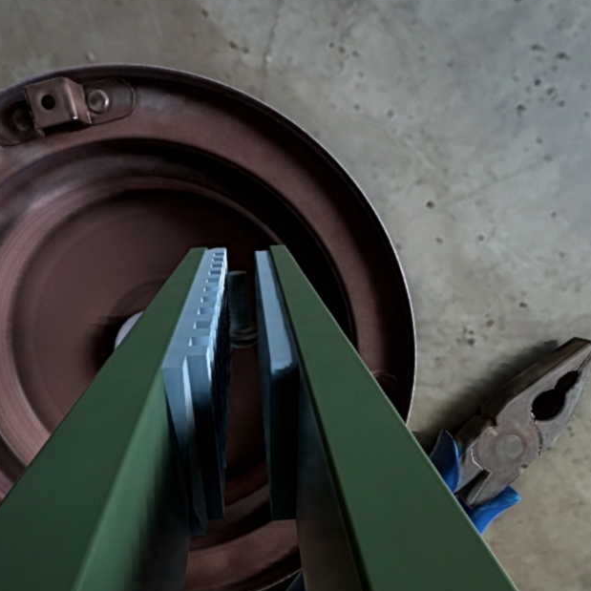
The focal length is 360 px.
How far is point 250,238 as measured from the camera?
14.9cm

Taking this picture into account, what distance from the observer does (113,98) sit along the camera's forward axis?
0.12 m

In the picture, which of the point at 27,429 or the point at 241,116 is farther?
the point at 27,429

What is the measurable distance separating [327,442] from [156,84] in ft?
0.42

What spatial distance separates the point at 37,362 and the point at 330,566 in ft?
0.56

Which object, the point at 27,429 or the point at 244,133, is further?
the point at 27,429

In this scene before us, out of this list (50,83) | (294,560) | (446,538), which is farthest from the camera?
(294,560)

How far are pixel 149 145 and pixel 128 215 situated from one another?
0.04 metres

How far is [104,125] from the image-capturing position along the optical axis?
116mm

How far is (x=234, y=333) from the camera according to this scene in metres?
0.07

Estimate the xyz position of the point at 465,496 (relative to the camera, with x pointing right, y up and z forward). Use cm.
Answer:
(7.8, -9.3, 16.4)

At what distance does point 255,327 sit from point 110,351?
0.11 meters

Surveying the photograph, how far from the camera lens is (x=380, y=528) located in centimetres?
1.8

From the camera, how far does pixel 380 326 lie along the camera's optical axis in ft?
0.42

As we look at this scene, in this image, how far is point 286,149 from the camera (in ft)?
0.40

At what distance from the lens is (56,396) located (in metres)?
0.15

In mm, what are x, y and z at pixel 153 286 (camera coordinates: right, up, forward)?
(-64, 4, 156)
